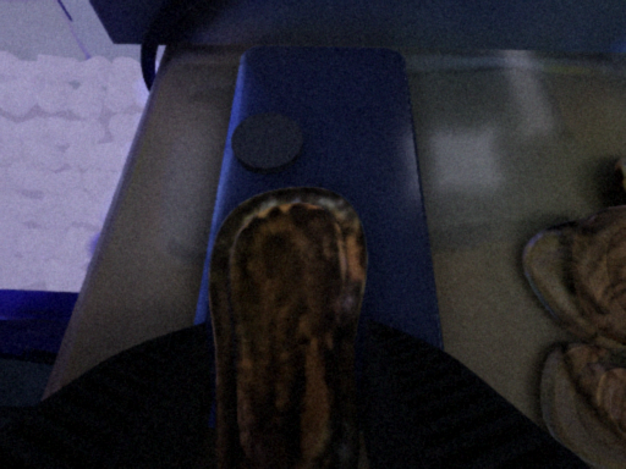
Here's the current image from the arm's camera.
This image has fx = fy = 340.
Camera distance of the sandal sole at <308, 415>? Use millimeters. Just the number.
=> 79
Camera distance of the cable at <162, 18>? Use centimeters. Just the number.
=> 15.5
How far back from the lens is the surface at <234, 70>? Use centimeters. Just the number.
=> 16.9
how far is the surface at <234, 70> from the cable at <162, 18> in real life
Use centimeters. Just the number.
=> 3.6
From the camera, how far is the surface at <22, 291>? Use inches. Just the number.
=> 8.6
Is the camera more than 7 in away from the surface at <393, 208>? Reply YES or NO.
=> NO
